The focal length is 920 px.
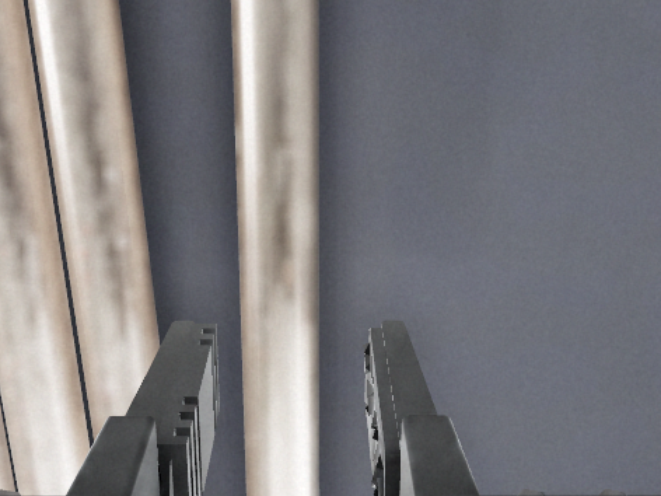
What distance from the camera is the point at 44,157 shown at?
15.3 centimetres

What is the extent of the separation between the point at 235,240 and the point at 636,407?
0.08 m

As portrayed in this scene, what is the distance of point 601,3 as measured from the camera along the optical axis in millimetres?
151

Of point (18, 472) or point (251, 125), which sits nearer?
point (251, 125)

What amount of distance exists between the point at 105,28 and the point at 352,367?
77 mm

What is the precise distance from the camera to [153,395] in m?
0.13

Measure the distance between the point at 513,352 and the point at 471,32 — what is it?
0.06m

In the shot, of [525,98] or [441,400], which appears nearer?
[525,98]

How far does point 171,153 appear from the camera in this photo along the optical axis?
16.0cm

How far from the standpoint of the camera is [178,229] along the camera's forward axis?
16.5 cm

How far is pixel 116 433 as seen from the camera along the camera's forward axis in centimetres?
11.1

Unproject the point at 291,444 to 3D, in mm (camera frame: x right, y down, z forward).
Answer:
(-7, 35, 166)

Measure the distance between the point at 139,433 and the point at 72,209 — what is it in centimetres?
5.3

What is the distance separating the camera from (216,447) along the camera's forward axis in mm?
181

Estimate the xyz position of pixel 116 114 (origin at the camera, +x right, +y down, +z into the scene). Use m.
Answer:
(-0.034, -0.022, 0.147)

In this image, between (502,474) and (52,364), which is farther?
(502,474)

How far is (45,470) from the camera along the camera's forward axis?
0.549 feet

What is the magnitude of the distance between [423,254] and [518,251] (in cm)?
1.7

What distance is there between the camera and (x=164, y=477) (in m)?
0.12

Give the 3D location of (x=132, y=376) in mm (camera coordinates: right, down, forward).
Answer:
(-35, 22, 161)

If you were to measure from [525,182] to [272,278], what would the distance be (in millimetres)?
48
